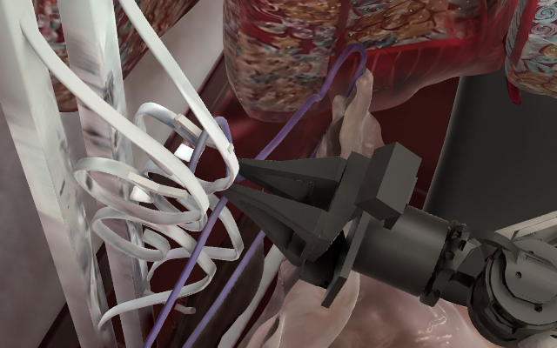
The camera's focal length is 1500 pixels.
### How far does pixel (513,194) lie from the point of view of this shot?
164.4 centimeters.

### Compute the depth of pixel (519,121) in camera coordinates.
168.0 centimeters.

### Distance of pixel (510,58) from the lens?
114.3 centimeters.

